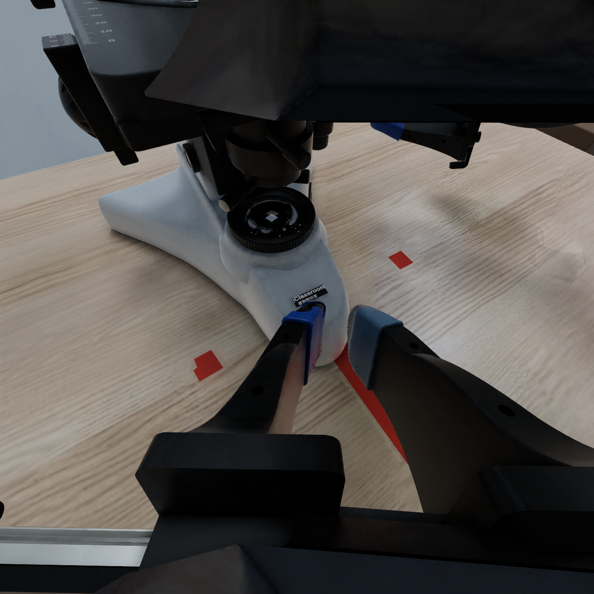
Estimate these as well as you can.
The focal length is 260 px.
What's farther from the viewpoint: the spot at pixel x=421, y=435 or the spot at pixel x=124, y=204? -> The spot at pixel x=124, y=204 is further.
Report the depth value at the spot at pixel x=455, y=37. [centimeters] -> Close to 1.7cm.
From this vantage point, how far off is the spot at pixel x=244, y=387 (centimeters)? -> I'd estimate 5.5cm.
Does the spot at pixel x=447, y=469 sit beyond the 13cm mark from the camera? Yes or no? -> No.
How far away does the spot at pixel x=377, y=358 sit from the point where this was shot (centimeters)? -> 9.2cm or so.
